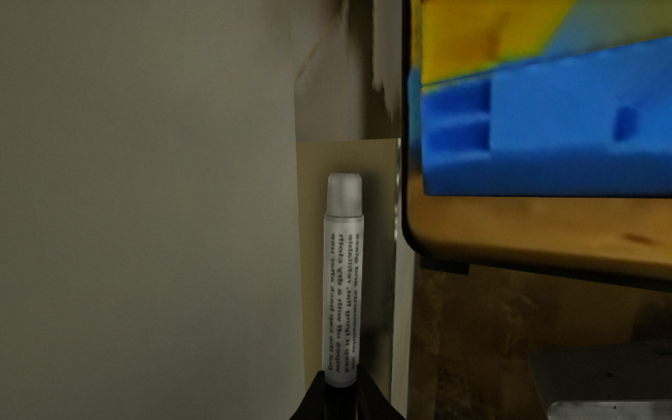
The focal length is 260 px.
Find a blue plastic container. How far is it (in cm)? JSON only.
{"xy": [581, 150], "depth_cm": 14.3}
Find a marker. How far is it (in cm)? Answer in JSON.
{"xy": [342, 352], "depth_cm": 11.6}
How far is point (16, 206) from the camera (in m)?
0.052
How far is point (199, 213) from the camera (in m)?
0.091
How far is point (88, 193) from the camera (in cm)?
6.3
